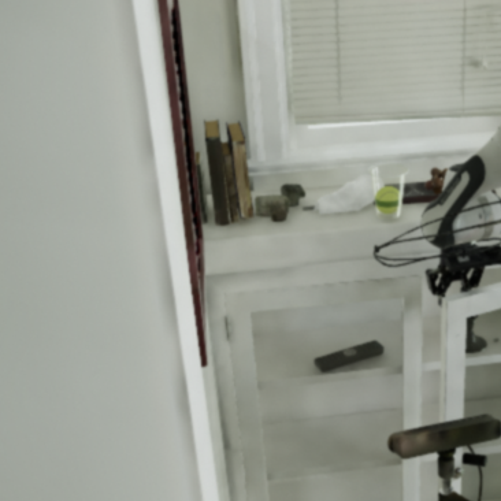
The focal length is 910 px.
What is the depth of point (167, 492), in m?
1.040
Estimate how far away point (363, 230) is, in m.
2.121
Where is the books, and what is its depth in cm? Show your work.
Position in the image: (214, 160)
Endpoints: (210, 120), (222, 225)
Size in the image = √((222 - 210)² + (225 - 120)²) = 106 px
Actual size ≈ 25.1 cm
Depth = focal length · actual size / size in the image = 910 · 25.1 / 106 = 215.5 cm
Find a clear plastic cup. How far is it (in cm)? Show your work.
Position in the image: (393, 188)
Endpoints: (388, 162), (388, 219)
Size in the image = 219 - 162 = 57 px
Actual size ≈ 13.5 cm
Depth = focal length · actual size / size in the image = 910 · 13.5 / 57 = 215.5 cm
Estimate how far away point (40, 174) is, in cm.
84.1
